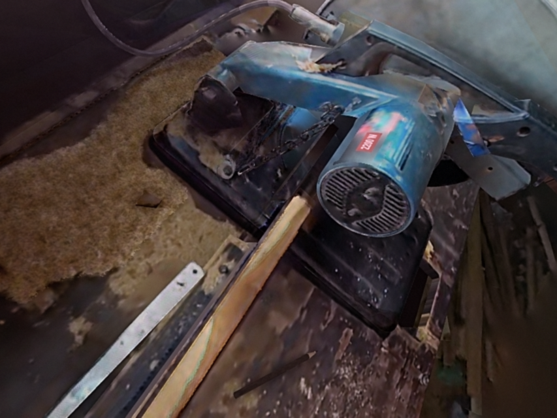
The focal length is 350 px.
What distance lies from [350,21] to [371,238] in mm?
317

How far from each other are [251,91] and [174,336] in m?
0.31

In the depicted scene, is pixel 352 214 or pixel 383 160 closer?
pixel 383 160

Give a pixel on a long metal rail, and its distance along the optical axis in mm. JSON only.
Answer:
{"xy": [181, 321], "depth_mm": 401}

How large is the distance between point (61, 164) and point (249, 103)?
26.9 cm

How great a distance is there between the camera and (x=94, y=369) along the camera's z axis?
0.35 metres

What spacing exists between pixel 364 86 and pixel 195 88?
0.21 meters

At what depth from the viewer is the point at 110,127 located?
1.479 feet

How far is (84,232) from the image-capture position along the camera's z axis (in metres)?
0.39

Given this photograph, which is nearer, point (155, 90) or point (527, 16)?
point (527, 16)

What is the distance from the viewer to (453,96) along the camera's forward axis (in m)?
0.43

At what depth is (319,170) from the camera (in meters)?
0.57

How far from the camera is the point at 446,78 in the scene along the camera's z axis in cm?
33.5

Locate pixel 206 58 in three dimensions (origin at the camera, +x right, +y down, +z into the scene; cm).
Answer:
(-11.6, -24.4, 56.7)

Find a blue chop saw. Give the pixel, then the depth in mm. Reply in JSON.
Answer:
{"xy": [383, 87], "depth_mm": 376}

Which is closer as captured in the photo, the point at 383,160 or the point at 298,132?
the point at 383,160

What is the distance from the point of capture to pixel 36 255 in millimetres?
362

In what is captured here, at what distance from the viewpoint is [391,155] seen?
0.32m

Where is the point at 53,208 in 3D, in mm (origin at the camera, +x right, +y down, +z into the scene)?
(-245, -1, 386)
